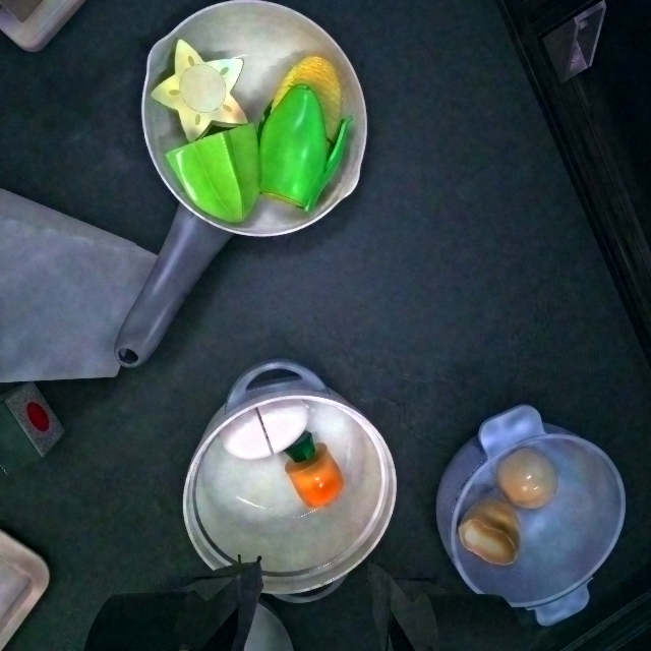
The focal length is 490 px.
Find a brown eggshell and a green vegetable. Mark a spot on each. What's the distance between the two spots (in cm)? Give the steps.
Brown eggshell: pixel (484, 519), depth ≈ 32.2 cm
Green vegetable: pixel (287, 175), depth ≈ 25.1 cm
Offset in the image plane ≈ 24.0 cm
Depth offset = 32.2 − 25.1 = 7.1 cm
Straight-line distance = √(offset in the image plane² + depth offset²) = √(24.0² + 7.1²) = 25.0 cm
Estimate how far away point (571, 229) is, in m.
0.334
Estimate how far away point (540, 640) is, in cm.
39.4
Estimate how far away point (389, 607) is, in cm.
14.8
